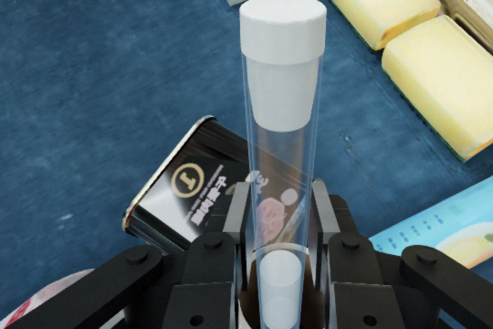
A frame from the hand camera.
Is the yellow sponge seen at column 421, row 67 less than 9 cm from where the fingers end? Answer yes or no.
No.
